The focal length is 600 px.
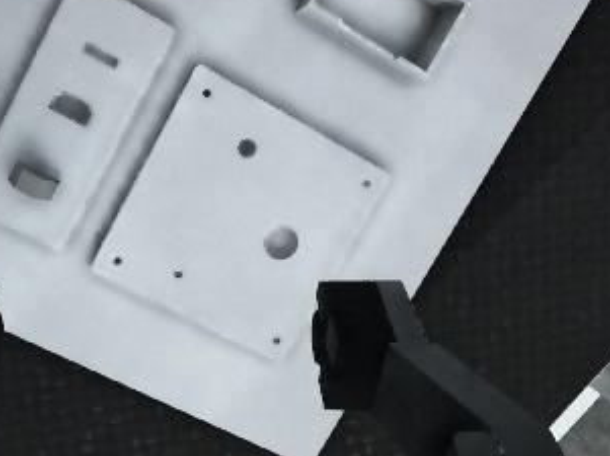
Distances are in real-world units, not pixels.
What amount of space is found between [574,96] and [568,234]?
0.074 metres

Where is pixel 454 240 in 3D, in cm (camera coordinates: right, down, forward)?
(7.7, 0.7, 34.0)

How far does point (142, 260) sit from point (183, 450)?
0.371 feet

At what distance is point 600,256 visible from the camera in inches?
14.44

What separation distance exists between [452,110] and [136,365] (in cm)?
20.6

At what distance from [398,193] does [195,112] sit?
0.370ft

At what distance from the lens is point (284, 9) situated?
11.19 inches

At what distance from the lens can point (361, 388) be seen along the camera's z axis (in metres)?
0.105

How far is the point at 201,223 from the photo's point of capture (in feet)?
0.929

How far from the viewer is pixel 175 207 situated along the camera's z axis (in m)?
0.278

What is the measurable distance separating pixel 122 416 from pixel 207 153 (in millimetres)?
147

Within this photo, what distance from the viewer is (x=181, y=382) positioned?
0.303 meters

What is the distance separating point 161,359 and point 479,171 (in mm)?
191

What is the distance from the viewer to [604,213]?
14.27 inches

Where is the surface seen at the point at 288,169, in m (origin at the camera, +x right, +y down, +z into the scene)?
(-0.010, -0.028, 0.291)

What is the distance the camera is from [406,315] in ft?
0.342

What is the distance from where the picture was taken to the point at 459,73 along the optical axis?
315 mm

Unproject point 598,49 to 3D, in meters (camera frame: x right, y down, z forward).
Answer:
(0.148, -0.093, 0.342)
